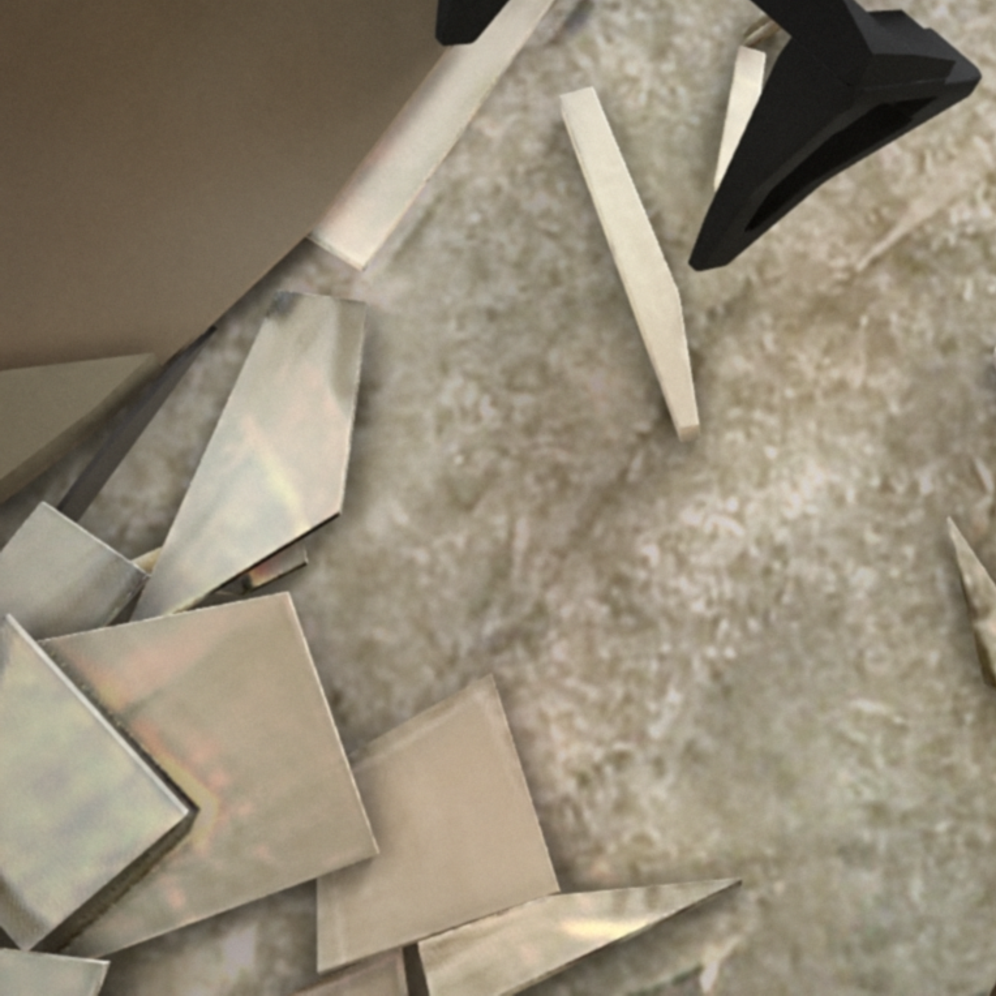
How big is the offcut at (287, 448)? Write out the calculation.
Real size ~ 9.8 cm
Endpoints: (227, 585), (354, 299)
Size in pixels = sqrt((354 - 227)**2 + (585 - 299)**2) = 313 px
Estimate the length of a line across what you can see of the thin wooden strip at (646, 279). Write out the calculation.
Real size ~ 11.3 cm
Endpoints: (578, 90), (698, 420)
Size in pixels = sqrt((698 - 578)**2 + (420 - 90)**2) = 351 px
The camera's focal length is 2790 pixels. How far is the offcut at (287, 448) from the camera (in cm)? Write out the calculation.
Distance from the camera = focal length * real size / size in pixels = 2790 * 9.8 / 313 = 87.4 cm
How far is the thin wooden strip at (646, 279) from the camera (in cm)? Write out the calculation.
Distance from the camera = focal length * real size / size in pixels = 2790 * 11.3 / 351 = 89.8 cm
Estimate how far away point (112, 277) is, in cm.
86.2
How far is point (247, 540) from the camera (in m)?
0.84
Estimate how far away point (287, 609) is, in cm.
81.4
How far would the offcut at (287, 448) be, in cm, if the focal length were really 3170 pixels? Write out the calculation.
Distance from the camera = focal length * real size / size in pixels = 3170 * 9.8 / 313 = 99.3 cm
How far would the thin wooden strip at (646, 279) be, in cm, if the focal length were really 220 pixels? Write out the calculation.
Distance from the camera = focal length * real size / size in pixels = 220 * 11.3 / 351 = 7.1 cm
